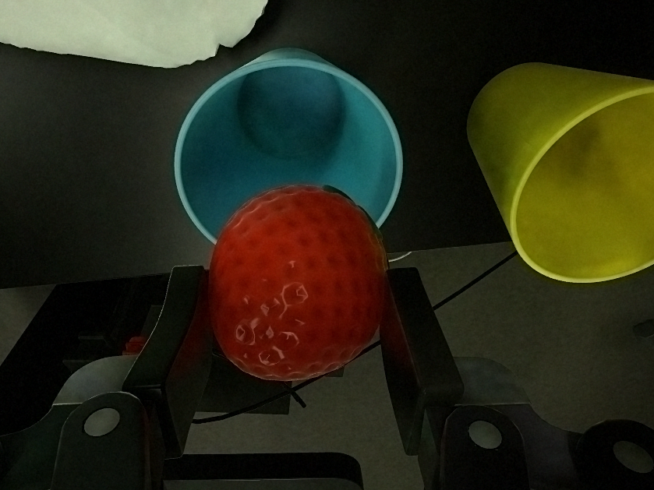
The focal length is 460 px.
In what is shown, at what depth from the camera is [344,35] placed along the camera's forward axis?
21.7 centimetres

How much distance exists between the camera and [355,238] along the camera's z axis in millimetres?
104

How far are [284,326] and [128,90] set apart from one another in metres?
0.182

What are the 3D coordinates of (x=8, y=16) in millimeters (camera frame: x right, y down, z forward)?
(-136, -97, 189)

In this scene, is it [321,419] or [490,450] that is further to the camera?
[321,419]

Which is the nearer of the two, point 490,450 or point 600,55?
point 490,450

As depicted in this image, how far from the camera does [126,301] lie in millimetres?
393

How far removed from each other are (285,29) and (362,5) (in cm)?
3.7

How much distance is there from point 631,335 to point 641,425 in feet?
5.216

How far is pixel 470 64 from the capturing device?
0.752ft

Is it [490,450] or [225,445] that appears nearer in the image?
[490,450]

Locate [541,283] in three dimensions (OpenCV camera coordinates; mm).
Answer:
(571, 105, 1270)

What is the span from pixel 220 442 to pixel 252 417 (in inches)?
7.02

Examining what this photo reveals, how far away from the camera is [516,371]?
145.9 cm

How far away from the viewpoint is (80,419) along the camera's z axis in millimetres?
67

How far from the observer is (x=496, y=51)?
227 millimetres

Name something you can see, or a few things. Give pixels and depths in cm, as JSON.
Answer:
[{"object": "yellow cup", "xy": [609, 183], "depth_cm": 21.9}, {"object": "red strawberry", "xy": [291, 296], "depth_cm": 9.5}]

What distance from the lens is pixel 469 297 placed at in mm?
1279
